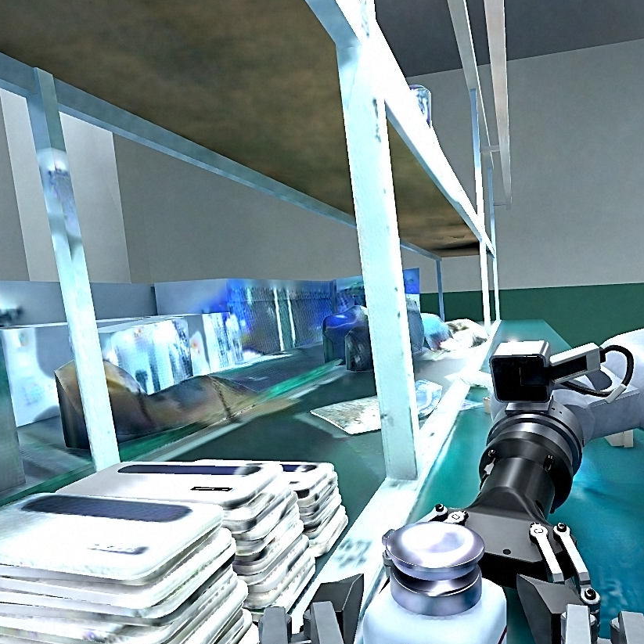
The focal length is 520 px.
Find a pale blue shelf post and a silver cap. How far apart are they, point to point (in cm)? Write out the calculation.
Pale blue shelf post: at (371, 158), depth ≈ 55.8 cm
Silver cap: at (422, 573), depth ≈ 20.8 cm
Offset in the image plane ≈ 32.5 cm
Depth offset = 55.8 - 20.8 = 35.0 cm
Straight-line distance = √(offset in the image plane² + depth offset²) = √(32.5² + 35.0²) = 47.8 cm
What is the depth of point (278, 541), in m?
0.39
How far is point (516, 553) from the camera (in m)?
0.31
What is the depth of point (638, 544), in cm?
45.4
